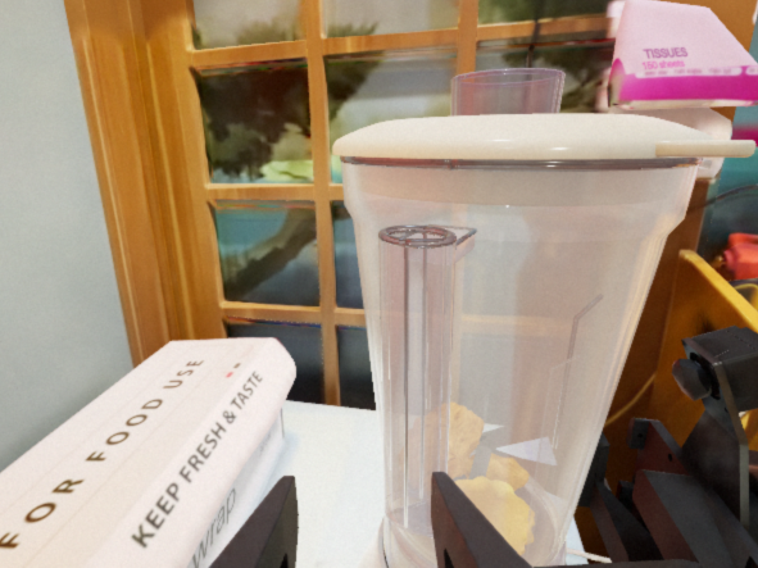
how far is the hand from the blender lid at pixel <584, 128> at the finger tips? 10.9 cm.
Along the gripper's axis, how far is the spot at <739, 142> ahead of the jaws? 3.1 cm.
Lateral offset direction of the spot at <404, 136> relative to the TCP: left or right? Right.
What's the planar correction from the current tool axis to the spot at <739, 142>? Right: 9.4 cm, up: 7.9 cm.
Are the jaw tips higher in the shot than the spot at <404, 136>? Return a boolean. False.
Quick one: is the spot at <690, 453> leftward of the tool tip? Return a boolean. False
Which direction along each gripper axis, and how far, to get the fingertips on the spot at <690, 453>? Right: 16.4 cm, down: 7.1 cm, forward: 9.5 cm.
